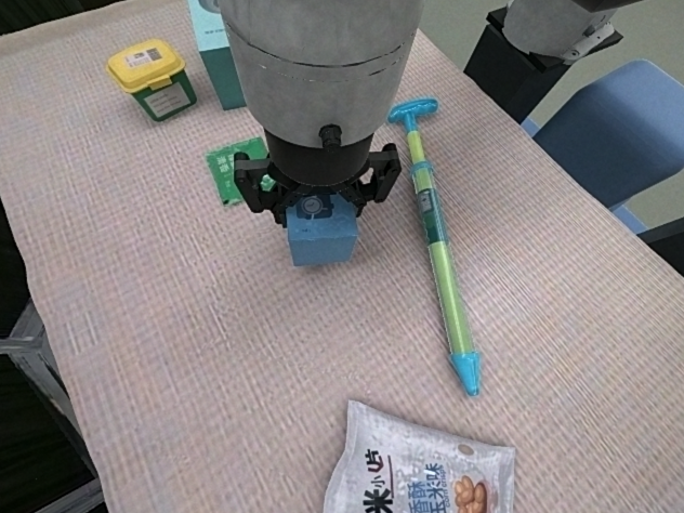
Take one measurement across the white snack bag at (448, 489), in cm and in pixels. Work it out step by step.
Physical size: about 18.3 cm
Opposite edges: (338, 460), (512, 506)
Apparent size = sqrt((512 - 338)^2 + (506 - 460)^2) = 180 px
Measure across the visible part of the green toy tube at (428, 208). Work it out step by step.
Physical size: about 38.4 cm
Opposite edges: (411, 100), (454, 366)
Apparent size = sqrt((454 - 411)^2 + (366 - 100)^2) = 269 px
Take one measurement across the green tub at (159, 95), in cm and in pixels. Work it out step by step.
Physical size: about 8.9 cm
Opposite edges: (134, 99), (178, 55)
Apparent size = sqrt((178 - 134)^2 + (99 - 55)^2) = 62 px
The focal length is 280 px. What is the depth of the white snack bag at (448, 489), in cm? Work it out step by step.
Depth = focal length * physical size / apparent size = 280 * 18.3 / 180 = 28.5 cm
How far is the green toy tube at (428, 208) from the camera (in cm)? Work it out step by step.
Depth = focal length * physical size / apparent size = 280 * 38.4 / 269 = 40.0 cm
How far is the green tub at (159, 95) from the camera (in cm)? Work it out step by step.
Depth = focal length * physical size / apparent size = 280 * 8.9 / 62 = 40.2 cm
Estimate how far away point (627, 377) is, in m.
0.33
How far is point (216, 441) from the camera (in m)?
0.29
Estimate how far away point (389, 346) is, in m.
0.34
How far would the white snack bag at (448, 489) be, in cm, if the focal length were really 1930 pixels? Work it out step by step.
Depth = focal length * physical size / apparent size = 1930 * 18.3 / 180 = 196.2 cm
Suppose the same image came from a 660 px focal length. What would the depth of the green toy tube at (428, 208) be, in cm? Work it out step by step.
Depth = focal length * physical size / apparent size = 660 * 38.4 / 269 = 94.2 cm
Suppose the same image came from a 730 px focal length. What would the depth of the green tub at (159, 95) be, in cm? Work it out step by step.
Depth = focal length * physical size / apparent size = 730 * 8.9 / 62 = 104.8 cm
